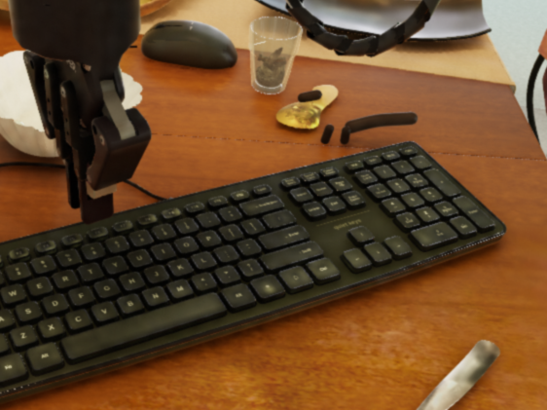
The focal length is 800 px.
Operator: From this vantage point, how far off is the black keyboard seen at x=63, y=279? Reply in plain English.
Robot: That's 547 millimeters.
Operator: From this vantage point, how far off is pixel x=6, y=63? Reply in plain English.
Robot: That's 743 millimeters.
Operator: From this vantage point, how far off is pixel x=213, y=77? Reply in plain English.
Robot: That's 846 millimeters.
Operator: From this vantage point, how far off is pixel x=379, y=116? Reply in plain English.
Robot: That's 757 millimeters.
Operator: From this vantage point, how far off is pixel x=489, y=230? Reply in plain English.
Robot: That's 665 millimeters.
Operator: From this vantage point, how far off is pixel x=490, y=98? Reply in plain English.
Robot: That's 869 millimeters.
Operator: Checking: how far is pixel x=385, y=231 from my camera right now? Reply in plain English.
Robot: The depth is 646 millimeters.
